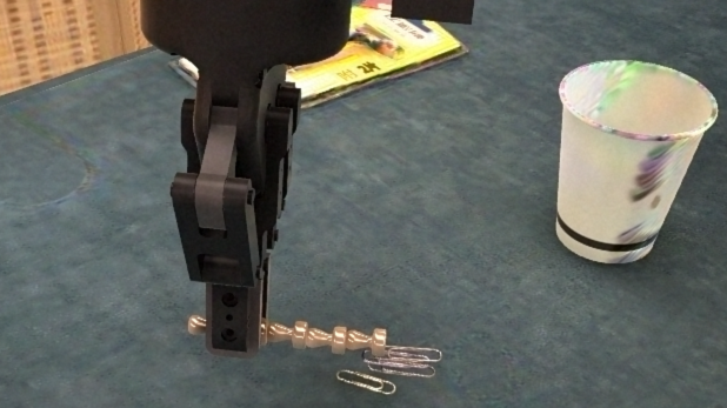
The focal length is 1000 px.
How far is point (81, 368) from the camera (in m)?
0.476
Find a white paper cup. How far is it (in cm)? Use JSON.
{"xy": [637, 159], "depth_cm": 48.8}
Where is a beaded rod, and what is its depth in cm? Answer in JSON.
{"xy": [333, 340], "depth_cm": 41.0}
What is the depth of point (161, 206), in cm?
57.6
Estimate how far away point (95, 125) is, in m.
0.643
